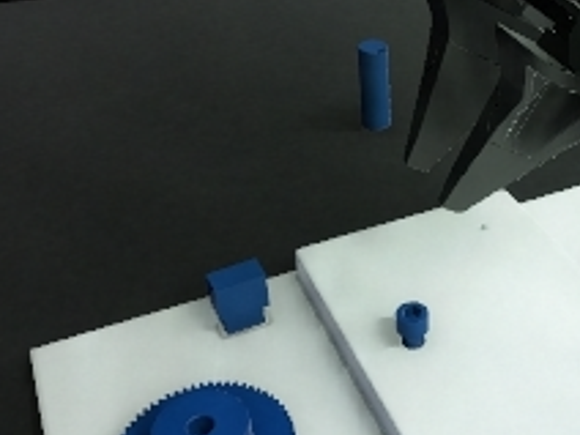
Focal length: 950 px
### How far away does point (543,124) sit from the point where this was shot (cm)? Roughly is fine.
Around 32 cm.

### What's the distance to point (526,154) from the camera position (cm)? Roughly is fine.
Around 33 cm.

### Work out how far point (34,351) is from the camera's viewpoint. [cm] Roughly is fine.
Around 41 cm.

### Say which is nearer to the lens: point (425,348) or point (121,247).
Point (425,348).

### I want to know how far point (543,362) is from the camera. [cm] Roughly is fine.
Around 35 cm.

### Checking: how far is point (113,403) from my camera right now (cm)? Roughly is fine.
Around 38 cm.

